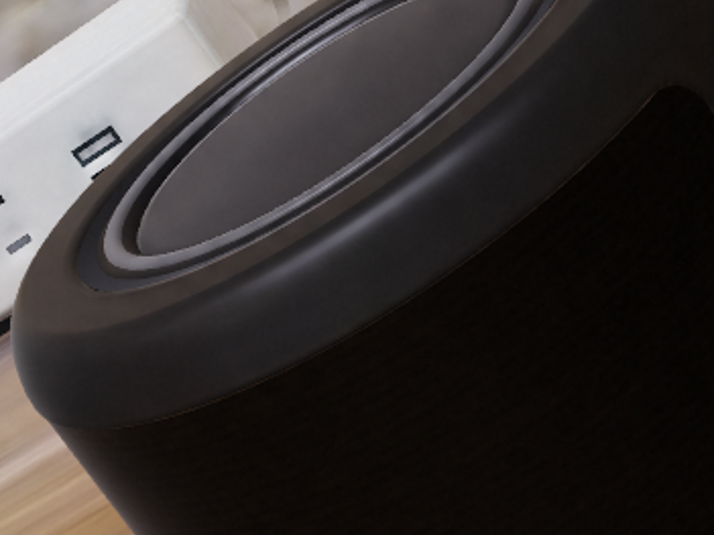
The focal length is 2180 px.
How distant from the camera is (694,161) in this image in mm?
187

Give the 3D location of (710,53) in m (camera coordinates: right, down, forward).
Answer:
(0.030, -0.018, 0.190)

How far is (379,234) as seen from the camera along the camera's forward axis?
0.178 meters

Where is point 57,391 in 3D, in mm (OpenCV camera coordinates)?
(-27, 11, 197)

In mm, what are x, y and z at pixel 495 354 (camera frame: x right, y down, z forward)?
(11, 7, 181)

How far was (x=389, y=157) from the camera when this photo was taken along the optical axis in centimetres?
18.5

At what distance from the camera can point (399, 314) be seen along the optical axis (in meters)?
0.179

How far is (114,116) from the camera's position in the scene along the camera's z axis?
568 millimetres

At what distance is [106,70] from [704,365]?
393 millimetres

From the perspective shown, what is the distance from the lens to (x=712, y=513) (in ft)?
0.620

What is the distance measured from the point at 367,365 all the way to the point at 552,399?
16 millimetres

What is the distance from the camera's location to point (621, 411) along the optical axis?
185 millimetres

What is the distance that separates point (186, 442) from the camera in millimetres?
189

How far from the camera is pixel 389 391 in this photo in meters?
0.181
